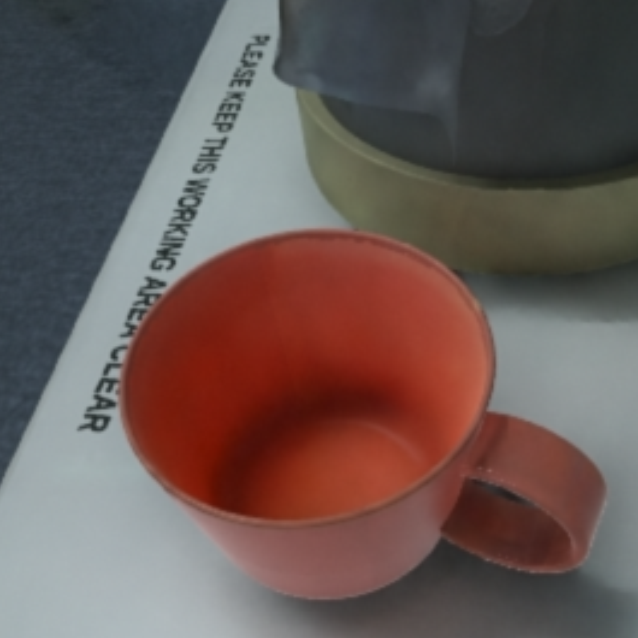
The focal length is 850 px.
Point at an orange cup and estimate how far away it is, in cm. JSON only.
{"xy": [328, 386], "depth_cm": 17.2}
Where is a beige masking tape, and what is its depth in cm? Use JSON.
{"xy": [434, 208], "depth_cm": 18.3}
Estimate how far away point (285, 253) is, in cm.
14.9
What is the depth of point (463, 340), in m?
0.139
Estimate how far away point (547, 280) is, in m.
0.191
